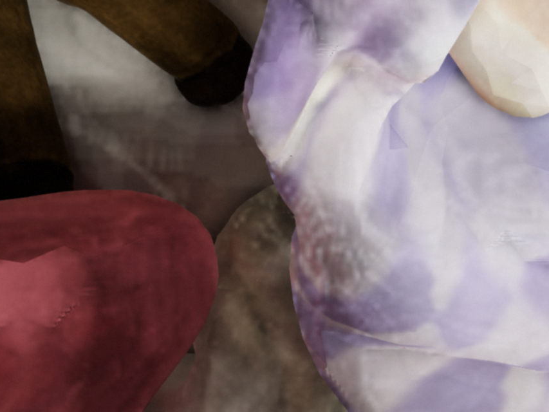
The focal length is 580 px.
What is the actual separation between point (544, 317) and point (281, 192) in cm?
5.7

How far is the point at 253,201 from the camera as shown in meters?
0.18

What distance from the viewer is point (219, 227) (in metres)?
0.20

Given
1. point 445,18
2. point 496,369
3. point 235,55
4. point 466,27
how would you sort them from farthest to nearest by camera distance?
point 235,55 → point 496,369 → point 466,27 → point 445,18

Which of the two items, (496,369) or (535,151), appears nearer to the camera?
(535,151)

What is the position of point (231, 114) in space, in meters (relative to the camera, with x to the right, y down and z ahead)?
(-0.015, -0.032, 0.201)

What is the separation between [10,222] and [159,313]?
40 mm

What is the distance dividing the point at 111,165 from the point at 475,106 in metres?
0.13

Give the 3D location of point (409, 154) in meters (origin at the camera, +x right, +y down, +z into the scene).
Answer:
(0.028, -0.011, 0.120)

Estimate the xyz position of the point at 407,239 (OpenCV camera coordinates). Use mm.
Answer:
(24, 6, 106)

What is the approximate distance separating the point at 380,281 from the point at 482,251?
2.3 centimetres

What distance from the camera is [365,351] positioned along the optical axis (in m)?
0.13

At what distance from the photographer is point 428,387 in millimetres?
129

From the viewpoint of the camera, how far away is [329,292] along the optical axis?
113 millimetres

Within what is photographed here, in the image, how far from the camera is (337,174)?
0.10 metres

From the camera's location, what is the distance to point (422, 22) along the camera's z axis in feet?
0.27

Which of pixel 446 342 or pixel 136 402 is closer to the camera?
pixel 446 342

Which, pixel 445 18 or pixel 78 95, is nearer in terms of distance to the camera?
pixel 445 18

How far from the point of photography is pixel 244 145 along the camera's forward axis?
20.1 cm

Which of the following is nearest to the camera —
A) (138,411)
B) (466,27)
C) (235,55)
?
(466,27)

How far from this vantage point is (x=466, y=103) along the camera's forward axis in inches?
4.84

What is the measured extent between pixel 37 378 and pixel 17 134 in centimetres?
7.3
